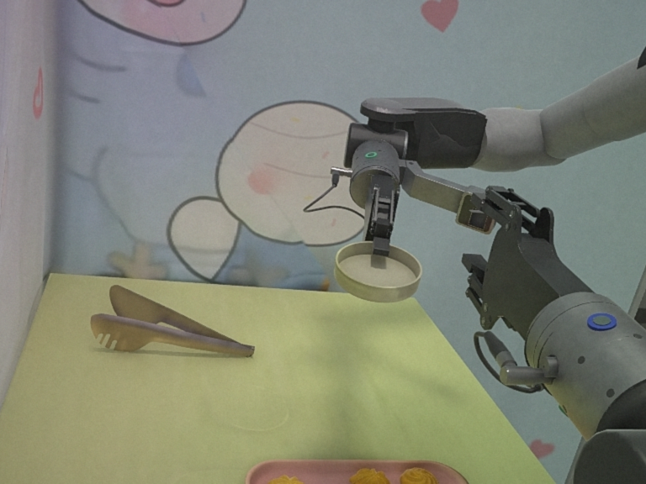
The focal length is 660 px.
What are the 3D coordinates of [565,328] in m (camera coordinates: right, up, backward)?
(0.122, -0.043, -0.329)

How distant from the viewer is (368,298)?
1.877 feet

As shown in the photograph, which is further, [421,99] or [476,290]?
[421,99]

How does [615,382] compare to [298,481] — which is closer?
[615,382]

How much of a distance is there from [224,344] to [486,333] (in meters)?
0.546

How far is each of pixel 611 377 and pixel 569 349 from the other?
0.099 feet

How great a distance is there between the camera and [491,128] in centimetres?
90.9

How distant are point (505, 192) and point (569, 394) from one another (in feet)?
0.584

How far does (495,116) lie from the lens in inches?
36.35

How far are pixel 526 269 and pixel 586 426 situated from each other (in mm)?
118

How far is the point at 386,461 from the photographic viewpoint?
0.704 m

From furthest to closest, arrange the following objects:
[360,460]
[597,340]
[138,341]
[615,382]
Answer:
[138,341] → [360,460] → [597,340] → [615,382]

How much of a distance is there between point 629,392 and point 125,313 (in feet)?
2.381

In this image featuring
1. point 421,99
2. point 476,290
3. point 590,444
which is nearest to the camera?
point 590,444

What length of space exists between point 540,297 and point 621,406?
4.11 inches

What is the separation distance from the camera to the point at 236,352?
2.820 ft

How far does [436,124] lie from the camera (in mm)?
855

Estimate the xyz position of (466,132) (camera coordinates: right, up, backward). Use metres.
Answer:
(0.194, 0.149, -0.888)

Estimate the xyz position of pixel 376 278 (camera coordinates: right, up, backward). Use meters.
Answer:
(0.049, -0.033, -0.601)

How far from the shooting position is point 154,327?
2.691 ft

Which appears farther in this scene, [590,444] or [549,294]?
[549,294]

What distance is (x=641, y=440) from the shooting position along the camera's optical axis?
246mm

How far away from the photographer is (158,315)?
0.880 m
